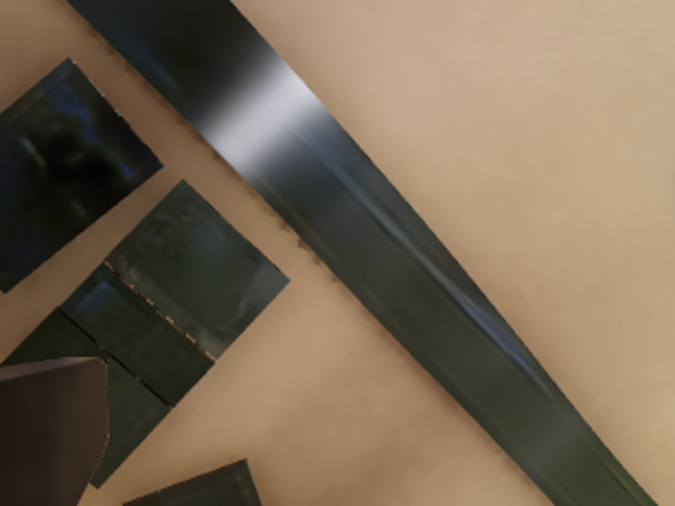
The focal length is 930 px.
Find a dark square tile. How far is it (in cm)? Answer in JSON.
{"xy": [187, 244], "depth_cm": 17.8}
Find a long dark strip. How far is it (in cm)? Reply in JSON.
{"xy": [261, 95], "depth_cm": 18.0}
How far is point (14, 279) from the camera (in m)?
0.17
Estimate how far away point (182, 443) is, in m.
0.18
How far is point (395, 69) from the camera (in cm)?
18.8
